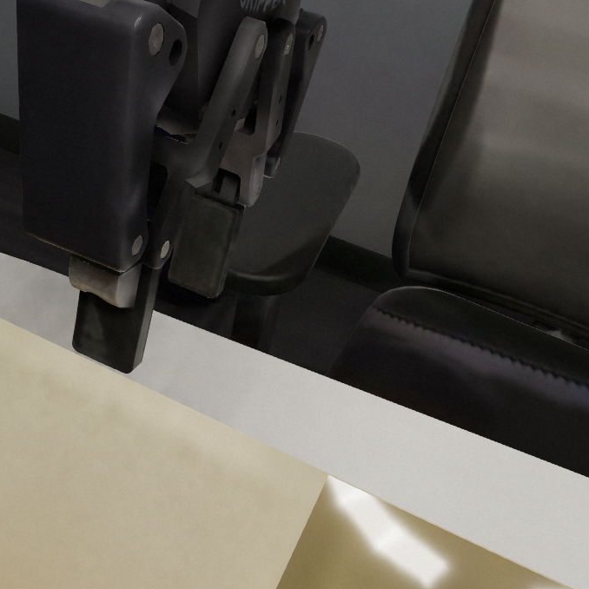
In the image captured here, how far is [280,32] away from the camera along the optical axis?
18.6 centimetres

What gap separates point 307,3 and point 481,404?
0.909 meters

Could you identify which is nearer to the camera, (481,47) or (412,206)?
(481,47)

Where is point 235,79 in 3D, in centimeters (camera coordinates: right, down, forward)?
(-1.5, -5.3, 16.4)

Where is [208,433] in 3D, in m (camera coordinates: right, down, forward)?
(-0.012, 0.019, 0.086)

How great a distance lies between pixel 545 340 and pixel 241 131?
2.022 ft

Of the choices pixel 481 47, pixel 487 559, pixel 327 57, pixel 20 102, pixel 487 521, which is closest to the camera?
pixel 487 559

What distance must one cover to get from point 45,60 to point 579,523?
307 mm

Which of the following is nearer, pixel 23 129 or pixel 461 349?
pixel 23 129

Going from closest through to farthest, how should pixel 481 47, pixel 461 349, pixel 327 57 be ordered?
1. pixel 481 47
2. pixel 461 349
3. pixel 327 57

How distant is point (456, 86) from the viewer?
64.2 centimetres

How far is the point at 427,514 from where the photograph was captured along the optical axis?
301mm

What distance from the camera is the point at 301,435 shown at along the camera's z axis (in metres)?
0.319

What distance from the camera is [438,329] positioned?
715mm

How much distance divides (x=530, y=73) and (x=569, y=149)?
3.39 inches

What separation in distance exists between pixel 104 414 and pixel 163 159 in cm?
9.4

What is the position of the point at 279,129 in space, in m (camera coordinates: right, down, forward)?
(-0.005, -0.054, 0.217)

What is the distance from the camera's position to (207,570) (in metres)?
0.080

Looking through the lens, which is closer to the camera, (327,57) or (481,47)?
(481,47)

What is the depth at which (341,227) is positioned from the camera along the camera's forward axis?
1.522m

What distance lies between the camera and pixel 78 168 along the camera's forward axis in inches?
5.36

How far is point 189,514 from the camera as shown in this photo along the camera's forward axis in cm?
8.2
